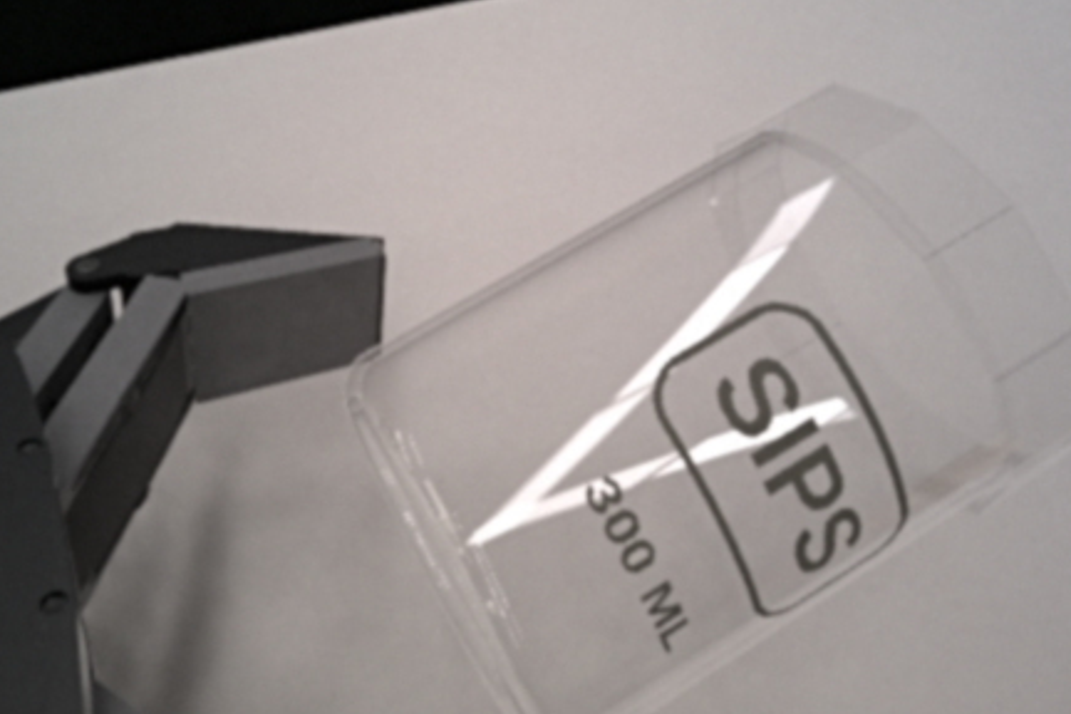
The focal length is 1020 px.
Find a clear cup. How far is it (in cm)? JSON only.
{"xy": [871, 368], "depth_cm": 14.3}
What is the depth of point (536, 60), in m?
0.323
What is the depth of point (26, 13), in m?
1.429
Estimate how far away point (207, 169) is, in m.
0.322
